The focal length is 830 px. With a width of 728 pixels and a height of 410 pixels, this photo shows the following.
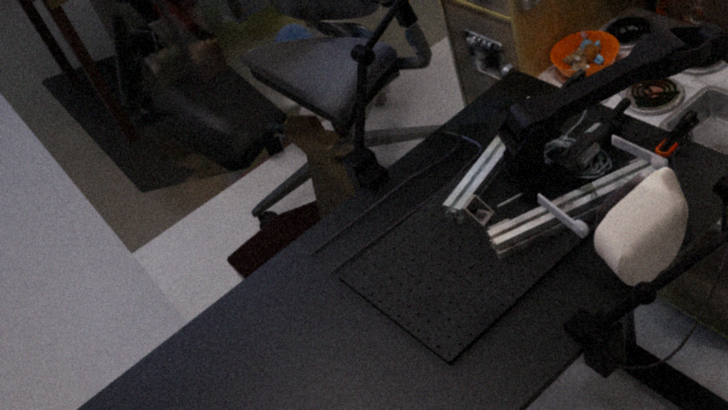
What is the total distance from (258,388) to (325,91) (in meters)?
1.143

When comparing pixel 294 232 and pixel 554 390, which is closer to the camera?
pixel 554 390

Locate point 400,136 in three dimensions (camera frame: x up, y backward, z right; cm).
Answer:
(22.9, -278.4, 12.2)

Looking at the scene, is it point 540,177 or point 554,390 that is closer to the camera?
point 540,177

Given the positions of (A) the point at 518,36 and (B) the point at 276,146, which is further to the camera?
(B) the point at 276,146

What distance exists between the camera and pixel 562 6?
2003 mm

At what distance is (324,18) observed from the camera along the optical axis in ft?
8.511

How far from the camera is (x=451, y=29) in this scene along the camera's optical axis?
85.62 inches

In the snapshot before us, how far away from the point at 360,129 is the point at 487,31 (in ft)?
1.778

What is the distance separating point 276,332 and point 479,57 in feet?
3.305

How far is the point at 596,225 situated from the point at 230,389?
669 millimetres

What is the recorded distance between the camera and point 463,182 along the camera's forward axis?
1566 millimetres

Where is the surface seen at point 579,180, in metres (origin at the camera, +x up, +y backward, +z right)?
(0.045, -1.542, 0.398)

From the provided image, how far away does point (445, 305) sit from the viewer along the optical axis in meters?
1.419

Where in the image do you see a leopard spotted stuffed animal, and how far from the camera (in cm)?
(576, 63), 197.1 cm

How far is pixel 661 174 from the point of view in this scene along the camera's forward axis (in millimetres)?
1291

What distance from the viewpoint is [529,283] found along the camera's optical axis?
4.603 feet

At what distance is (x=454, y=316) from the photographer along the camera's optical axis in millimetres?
1396

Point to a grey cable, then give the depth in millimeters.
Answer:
[591,170], 1525 millimeters
